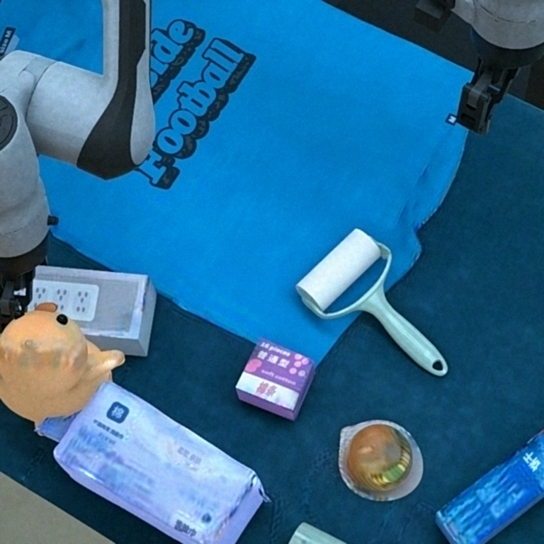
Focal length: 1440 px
measured depth of the round container at (365,448) - 5.2 ft.
lens-to-light purple wipes pack at (124,456) distance - 5.0 ft.
distant one of pixel (249,190), pixel (104,0) - Pixel (249,190).
true distance the light purple wipes pack at (124,456) to the small purple box at (261,382) - 0.6 ft.
camera range to the lint roller at (366,250) - 5.5 ft.
